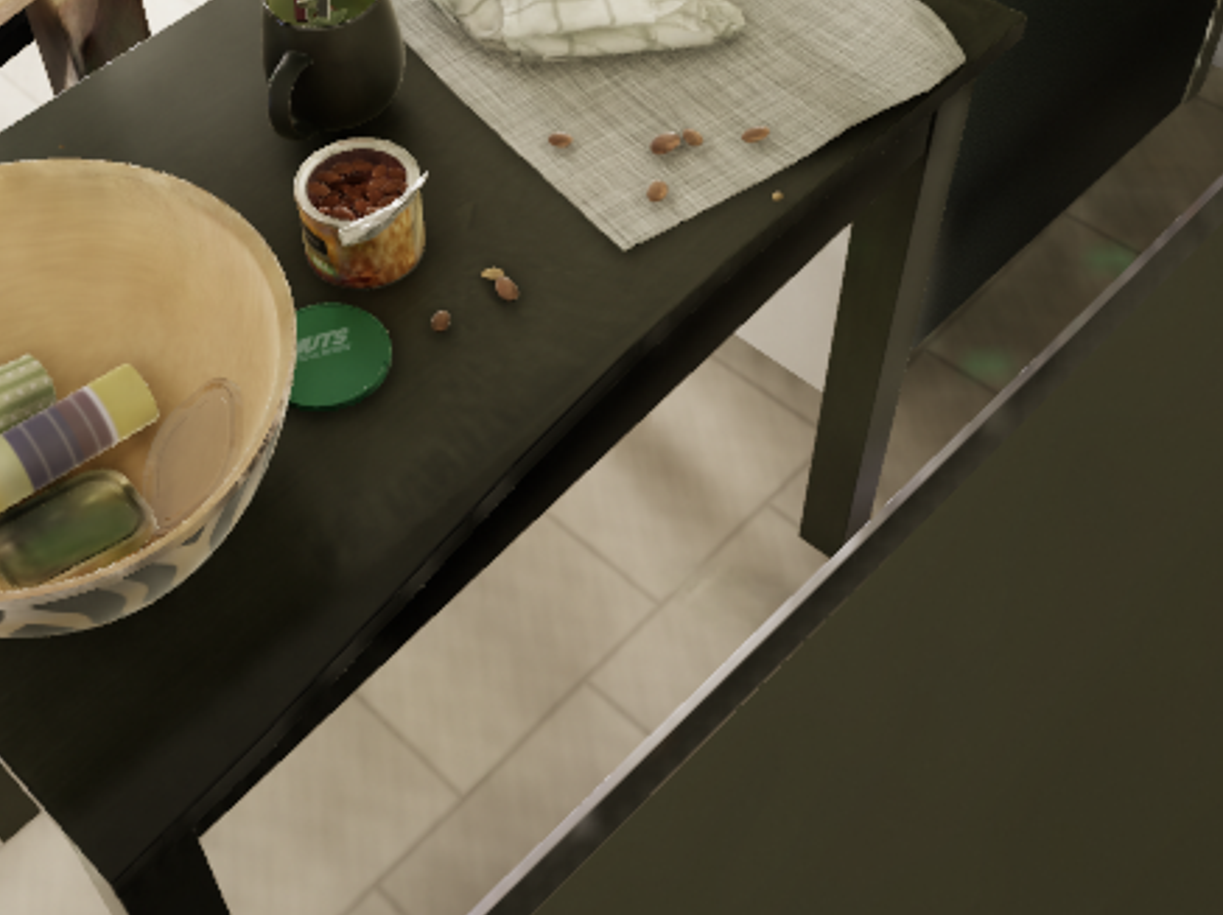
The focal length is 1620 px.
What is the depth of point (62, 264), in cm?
102.8
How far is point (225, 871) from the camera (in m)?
1.609
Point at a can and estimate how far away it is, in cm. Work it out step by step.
Position in the image: (393, 250)
Endpoints: (361, 137), (361, 290)
Size in pixels = 290 - 137 = 153 px
Actual size ≈ 10.6 cm
Distance from the camera = focal length · actual size / size in pixels = 1620 · 10.6 / 153 = 112.2 cm
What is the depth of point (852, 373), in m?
1.553
